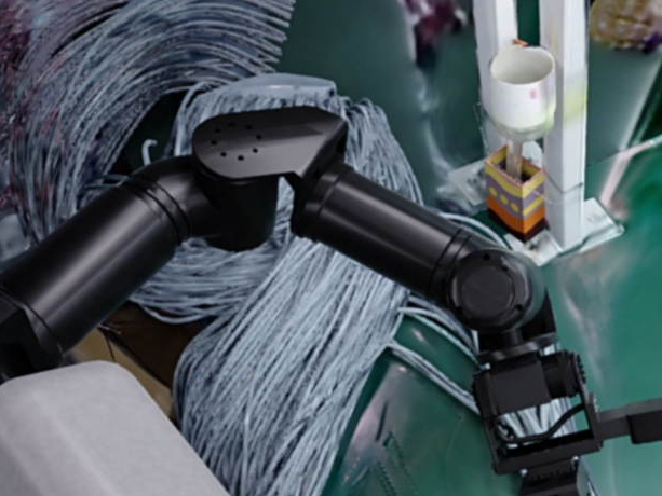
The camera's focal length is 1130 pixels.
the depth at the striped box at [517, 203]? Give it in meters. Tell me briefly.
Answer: It's about 1.49 m away.
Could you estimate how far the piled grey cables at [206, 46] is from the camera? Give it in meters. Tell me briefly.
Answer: 1.73 m, roughly.
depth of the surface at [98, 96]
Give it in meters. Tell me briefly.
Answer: The surface at [98, 96] sits about 1.66 m away.
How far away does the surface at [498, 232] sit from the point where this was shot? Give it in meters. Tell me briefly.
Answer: 1.58 m, roughly.
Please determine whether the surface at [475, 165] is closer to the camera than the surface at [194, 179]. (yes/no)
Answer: no
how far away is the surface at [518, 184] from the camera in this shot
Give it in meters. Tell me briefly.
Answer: It's roughly 1.46 m from the lens.
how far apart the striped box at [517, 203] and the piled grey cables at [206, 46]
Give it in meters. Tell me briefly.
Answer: Just about 0.55 m.
